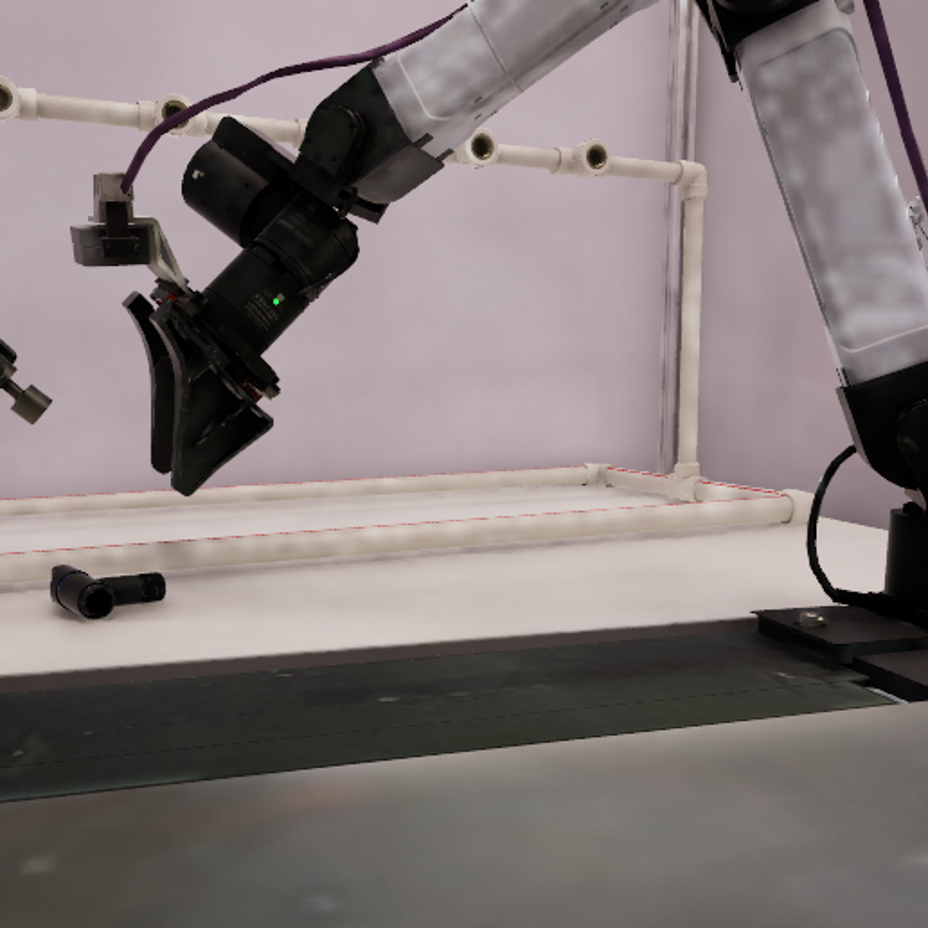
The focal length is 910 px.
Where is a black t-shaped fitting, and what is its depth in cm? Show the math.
Pixel: (76, 596)
Edges: (50, 589), (163, 598)
Apparent size = √((163 - 50)² + (598 - 589)²) = 113 px
True size ≈ 7.3 cm
Distance from the camera = focal length · true size / apparent size = 910 · 7.3 / 113 = 58.8 cm
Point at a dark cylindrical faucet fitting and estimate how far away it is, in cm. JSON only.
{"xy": [27, 403], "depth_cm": 64.5}
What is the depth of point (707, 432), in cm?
127.2
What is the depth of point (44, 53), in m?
1.085
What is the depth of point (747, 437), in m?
1.184
